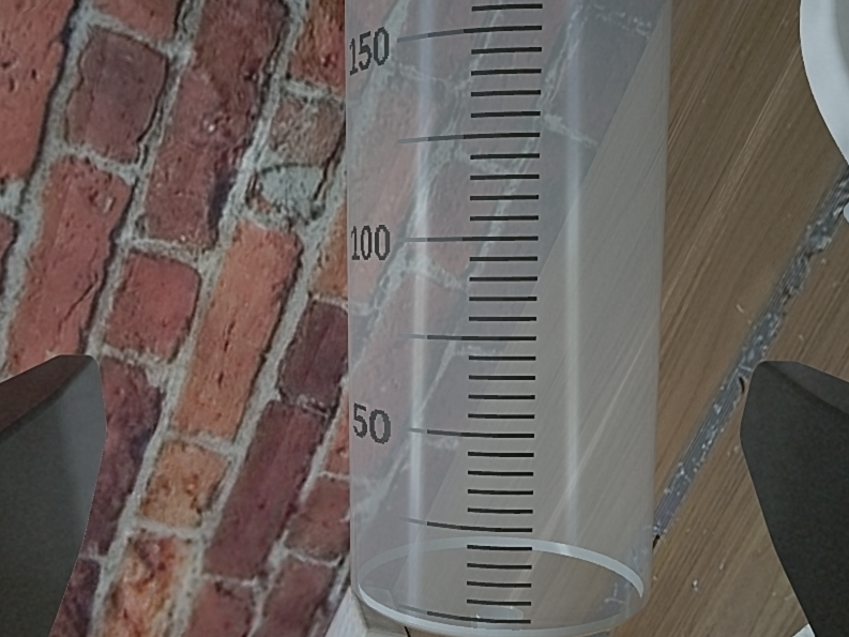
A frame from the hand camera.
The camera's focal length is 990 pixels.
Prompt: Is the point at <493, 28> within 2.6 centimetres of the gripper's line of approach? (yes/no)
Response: No.

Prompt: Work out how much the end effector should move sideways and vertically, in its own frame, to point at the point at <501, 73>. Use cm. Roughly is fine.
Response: right by 1, then up by 3

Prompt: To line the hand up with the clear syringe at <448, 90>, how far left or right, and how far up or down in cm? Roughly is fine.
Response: right by 0, then up by 3

